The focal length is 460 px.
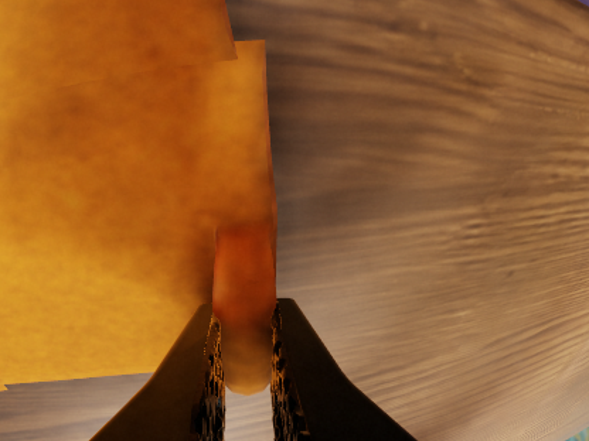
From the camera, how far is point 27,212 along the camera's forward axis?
0.260ft

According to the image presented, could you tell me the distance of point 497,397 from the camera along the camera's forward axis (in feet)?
0.879

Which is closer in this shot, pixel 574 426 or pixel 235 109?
pixel 235 109

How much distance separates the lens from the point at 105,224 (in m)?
0.085

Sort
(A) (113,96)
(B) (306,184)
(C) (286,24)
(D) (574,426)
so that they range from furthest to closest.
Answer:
(D) (574,426) → (B) (306,184) → (C) (286,24) → (A) (113,96)

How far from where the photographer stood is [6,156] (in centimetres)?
7.2

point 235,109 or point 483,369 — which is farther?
point 483,369

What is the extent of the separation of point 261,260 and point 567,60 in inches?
5.12

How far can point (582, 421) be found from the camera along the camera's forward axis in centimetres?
44.3

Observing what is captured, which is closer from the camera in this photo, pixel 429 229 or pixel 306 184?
pixel 306 184

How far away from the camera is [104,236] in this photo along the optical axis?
0.086 m

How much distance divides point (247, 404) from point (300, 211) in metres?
0.092

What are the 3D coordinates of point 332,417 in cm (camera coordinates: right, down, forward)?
(0.5, 2.5, 5.4)

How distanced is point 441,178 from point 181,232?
0.089 metres

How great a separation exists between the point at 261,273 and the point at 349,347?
0.339 ft

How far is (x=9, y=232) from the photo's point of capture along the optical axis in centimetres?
8.0

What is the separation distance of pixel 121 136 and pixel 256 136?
0.025 metres

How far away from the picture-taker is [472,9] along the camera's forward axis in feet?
0.371

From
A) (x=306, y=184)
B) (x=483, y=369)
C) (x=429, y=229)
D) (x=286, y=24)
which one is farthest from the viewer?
(x=483, y=369)

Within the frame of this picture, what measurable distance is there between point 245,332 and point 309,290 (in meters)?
0.069

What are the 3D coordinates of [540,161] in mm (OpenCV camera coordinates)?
(93, -22, 156)

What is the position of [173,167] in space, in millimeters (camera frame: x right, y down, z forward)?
(-22, -10, 83)

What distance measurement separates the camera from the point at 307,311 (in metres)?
0.155
